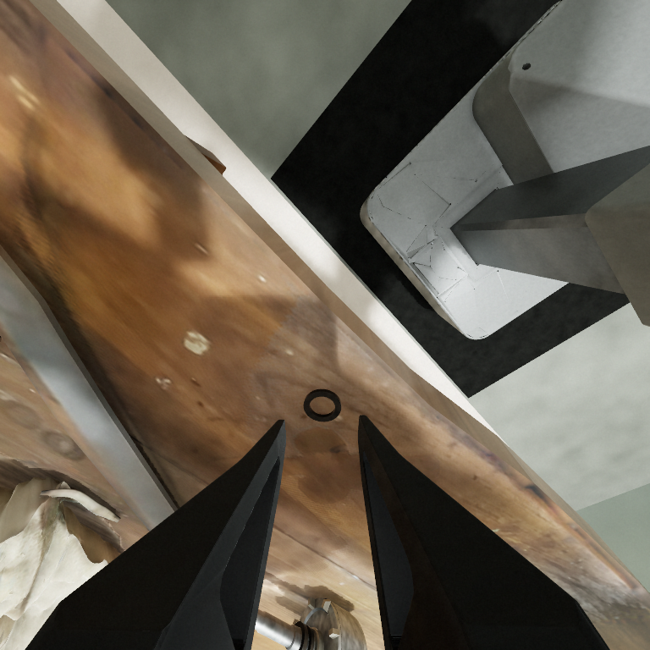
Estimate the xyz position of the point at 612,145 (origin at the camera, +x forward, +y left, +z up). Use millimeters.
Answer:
(342, -428, 268)

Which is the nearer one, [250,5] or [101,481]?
[101,481]

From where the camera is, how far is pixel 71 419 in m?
0.13

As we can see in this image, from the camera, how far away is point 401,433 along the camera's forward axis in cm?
12.6

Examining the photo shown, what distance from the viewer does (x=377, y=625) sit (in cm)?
20.9

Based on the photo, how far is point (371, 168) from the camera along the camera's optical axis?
0.71 meters

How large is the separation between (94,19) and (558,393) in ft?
6.61

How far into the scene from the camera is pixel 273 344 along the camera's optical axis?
0.11 meters

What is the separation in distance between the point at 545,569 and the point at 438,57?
101.1 cm

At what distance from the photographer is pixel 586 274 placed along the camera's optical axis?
0.30 m

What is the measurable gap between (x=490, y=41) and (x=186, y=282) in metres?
1.00

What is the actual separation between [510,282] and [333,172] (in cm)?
59.9

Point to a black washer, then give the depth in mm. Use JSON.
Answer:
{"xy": [309, 397], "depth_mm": 117}

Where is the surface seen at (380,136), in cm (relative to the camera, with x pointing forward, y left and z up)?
(68.5, -16.6, 56.3)

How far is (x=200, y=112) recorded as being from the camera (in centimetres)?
69.6

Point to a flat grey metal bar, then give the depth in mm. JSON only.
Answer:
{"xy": [118, 461], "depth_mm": 140}

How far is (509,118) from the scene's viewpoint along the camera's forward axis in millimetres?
408

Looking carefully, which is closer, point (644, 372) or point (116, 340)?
point (116, 340)
